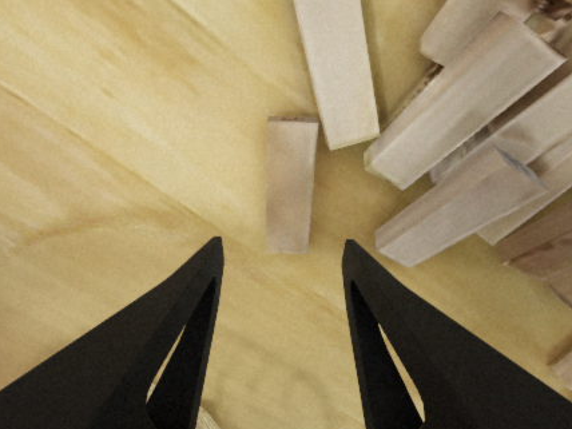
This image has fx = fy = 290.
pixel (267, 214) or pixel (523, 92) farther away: pixel (267, 214)
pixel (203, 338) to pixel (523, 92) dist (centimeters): 13.1
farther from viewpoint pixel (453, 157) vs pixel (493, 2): pixel (453, 157)
